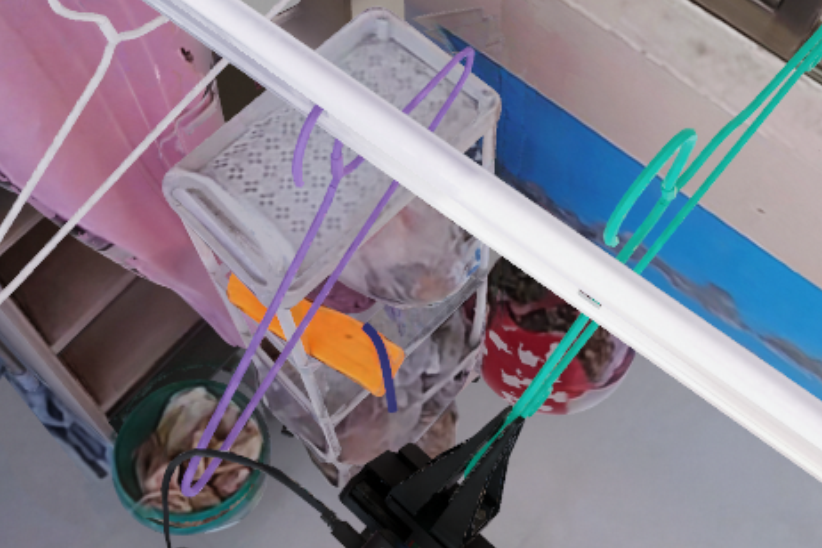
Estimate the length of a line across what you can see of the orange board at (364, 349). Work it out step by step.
Physical size ≈ 6.5 cm
Edge pixels: (345, 377), (377, 332)
Size in the image = sqrt((377 - 345)^2 + (377 - 332)^2) = 55 px
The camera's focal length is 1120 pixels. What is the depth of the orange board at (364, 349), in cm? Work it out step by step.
Depth = focal length * physical size / size in the image = 1120 * 6.5 / 55 = 132.4 cm
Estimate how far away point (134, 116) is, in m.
1.20
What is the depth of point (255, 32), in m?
0.61
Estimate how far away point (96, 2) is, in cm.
108.7
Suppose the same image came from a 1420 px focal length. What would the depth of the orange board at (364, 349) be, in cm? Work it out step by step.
Depth = focal length * physical size / size in the image = 1420 * 6.5 / 55 = 167.8 cm
